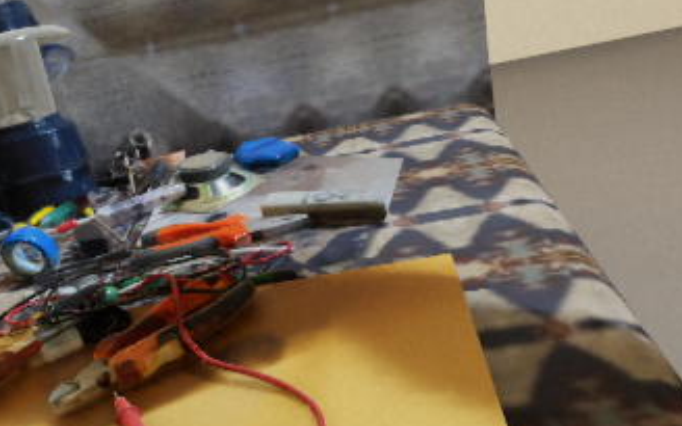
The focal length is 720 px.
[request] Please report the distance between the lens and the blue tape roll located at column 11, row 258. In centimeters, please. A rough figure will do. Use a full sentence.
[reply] The range from the camera to the blue tape roll located at column 11, row 258 is 62 cm.
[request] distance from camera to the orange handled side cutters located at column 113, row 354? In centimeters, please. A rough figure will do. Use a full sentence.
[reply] Looking through the camera, the orange handled side cutters located at column 113, row 354 is about 42 cm away.
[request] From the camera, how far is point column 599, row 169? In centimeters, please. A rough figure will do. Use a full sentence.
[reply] The camera is separated from point column 599, row 169 by 177 cm.
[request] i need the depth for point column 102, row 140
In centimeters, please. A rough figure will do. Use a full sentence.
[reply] Point column 102, row 140 sits 91 cm from the camera.
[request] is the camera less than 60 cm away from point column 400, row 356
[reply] Yes
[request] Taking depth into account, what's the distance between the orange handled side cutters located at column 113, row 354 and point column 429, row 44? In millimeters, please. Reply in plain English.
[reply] Straight-line distance, the orange handled side cutters located at column 113, row 354 to point column 429, row 44: 586 mm.
